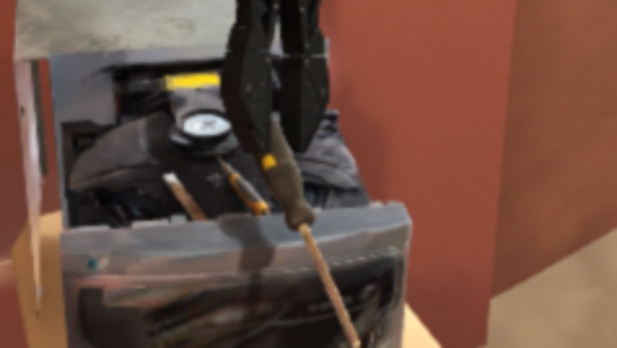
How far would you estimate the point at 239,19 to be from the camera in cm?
92.8

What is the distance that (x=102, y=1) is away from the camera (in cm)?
134.0

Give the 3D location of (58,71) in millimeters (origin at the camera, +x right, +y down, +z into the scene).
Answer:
(-243, -99, 1229)

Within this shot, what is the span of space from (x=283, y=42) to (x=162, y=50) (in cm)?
30.1

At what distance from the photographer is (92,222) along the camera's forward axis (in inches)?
41.73

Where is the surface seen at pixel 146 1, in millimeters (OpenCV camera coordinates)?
(-172, -183, 1343)

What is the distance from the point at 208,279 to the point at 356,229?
0.397 feet

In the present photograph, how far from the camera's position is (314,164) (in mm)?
1136

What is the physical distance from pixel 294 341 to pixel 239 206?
136 millimetres

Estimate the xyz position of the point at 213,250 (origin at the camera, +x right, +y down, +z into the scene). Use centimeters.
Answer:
(-7.1, 5.7, 96.3)

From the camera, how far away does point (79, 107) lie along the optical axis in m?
1.255

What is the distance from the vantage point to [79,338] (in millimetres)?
994

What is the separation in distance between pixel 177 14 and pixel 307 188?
297mm

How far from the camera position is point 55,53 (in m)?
1.240

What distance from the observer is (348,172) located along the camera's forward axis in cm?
112.5

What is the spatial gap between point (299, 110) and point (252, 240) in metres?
0.107

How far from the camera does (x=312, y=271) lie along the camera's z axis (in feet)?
3.218
